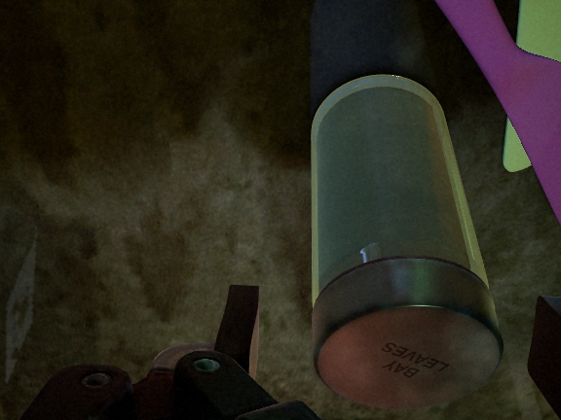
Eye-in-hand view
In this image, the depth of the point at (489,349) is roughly 147 mm.
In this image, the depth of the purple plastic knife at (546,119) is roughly 204 mm.
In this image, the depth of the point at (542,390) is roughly 156 mm.
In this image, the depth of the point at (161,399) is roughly 116 mm.
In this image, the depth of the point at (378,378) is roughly 156 mm.
